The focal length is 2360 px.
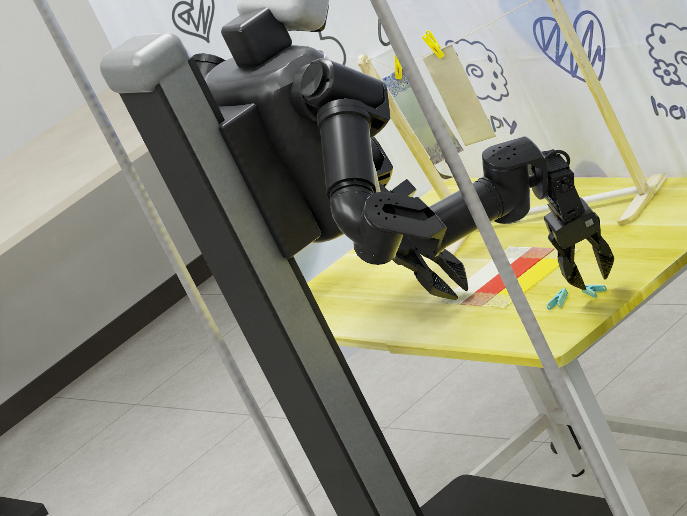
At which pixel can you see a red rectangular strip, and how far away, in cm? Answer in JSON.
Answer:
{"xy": [484, 293], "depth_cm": 450.3}

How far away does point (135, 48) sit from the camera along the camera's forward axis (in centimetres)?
411.5

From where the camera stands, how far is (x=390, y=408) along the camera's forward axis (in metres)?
6.149

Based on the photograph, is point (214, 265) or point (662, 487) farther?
point (662, 487)

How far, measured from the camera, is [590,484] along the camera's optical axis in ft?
17.342

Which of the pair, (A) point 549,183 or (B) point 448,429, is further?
(B) point 448,429

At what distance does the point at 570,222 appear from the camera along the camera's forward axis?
162.52 inches

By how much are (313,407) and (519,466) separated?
1.288 meters

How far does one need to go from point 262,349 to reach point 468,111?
661 millimetres

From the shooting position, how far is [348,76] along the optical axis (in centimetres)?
409.4

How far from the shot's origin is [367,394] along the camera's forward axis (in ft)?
20.671

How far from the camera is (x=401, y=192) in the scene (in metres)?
4.428

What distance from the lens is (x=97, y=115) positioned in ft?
15.567

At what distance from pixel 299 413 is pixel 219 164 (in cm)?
52.3

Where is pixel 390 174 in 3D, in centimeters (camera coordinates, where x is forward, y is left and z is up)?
(457.7, -9.2, 16.2)

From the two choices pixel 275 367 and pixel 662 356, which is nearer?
pixel 275 367

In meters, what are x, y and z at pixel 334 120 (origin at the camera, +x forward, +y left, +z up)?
(4.049, 0.015, 0.235)

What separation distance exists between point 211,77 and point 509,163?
2.126 feet

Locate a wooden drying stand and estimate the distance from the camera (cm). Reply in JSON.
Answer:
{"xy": [568, 30], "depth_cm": 446.2}
